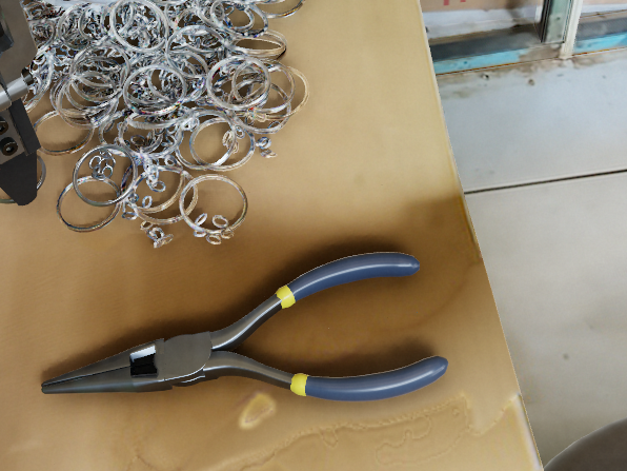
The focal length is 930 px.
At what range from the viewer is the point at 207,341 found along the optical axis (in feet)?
0.972

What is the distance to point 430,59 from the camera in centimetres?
36.4

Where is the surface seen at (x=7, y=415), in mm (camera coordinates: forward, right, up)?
(298, -99, -58)

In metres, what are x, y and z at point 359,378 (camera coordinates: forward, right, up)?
(0.285, 0.014, -0.043)

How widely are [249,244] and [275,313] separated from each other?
3.1cm

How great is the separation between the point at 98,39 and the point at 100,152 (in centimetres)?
5.2

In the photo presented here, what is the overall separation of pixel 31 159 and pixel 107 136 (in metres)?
0.051

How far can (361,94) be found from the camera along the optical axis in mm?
358

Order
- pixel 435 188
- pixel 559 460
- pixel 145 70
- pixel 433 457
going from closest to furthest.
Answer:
pixel 433 457 → pixel 435 188 → pixel 145 70 → pixel 559 460

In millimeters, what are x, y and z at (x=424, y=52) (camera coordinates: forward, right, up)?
(366, 44, 73)

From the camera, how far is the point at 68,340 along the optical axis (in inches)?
12.23

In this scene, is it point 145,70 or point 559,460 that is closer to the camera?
point 145,70

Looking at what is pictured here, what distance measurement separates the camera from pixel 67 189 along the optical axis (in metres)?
0.342

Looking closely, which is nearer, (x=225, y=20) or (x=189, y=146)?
(x=189, y=146)

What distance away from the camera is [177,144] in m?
0.342

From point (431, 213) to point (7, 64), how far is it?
151 mm

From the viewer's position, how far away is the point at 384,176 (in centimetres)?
33.6

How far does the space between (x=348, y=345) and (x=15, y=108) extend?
0.130 m

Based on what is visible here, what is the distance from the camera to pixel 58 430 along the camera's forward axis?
0.964 ft

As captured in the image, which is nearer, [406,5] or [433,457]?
[433,457]

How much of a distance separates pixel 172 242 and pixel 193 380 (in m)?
0.056

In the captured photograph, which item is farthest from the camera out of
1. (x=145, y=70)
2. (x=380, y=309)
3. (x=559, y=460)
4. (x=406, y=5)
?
(x=559, y=460)

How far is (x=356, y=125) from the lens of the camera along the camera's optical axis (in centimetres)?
35.0
